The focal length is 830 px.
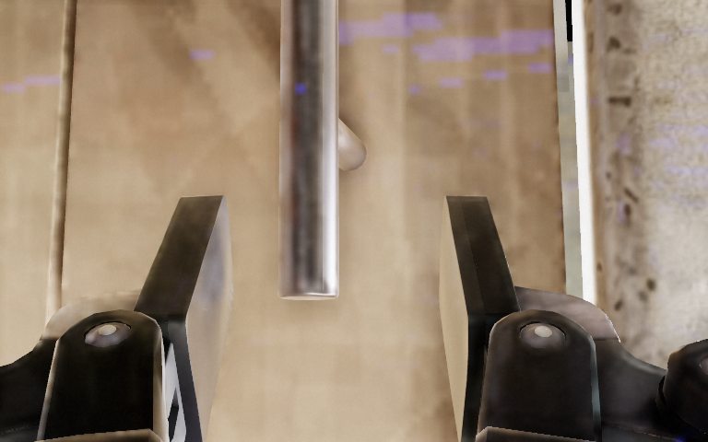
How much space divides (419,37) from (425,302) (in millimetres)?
64

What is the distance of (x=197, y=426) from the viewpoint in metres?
0.109

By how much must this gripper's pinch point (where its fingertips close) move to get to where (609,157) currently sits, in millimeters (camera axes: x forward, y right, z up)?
(8, 49, 16)

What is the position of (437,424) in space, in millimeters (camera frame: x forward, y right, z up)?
(184, 19, -45)

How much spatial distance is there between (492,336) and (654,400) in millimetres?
19

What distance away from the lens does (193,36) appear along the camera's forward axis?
0.708ft

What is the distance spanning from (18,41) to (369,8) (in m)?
0.100

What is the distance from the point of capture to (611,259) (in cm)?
14.6

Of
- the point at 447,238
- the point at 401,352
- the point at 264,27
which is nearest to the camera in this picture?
the point at 447,238

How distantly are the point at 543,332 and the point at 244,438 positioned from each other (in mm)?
119

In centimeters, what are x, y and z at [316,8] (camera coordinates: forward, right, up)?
(16.7, -0.8, 4.3)

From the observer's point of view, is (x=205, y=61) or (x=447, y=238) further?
(x=205, y=61)

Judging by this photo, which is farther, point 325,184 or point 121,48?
point 121,48

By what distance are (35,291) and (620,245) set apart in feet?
0.489

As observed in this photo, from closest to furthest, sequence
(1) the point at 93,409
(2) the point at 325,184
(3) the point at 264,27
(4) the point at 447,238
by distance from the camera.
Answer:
(1) the point at 93,409
(4) the point at 447,238
(2) the point at 325,184
(3) the point at 264,27

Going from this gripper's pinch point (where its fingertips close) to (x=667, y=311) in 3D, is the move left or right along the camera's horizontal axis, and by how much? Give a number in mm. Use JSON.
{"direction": "right", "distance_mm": 56}

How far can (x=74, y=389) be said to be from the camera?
0.085 m

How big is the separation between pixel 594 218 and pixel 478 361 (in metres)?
0.058

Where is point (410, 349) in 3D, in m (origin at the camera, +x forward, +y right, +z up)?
(0.188, 0.013, -0.029)

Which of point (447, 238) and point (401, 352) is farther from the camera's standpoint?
point (401, 352)

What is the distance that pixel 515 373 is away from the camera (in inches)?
3.44

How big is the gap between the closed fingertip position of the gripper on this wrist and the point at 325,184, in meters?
0.024

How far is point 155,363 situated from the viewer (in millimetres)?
89

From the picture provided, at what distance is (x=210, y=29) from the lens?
21.5 cm

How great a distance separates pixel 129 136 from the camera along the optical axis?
216mm

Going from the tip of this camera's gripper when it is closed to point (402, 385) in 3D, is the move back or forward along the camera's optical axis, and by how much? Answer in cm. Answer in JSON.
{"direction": "forward", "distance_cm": 4.7}

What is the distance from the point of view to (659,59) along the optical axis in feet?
0.480
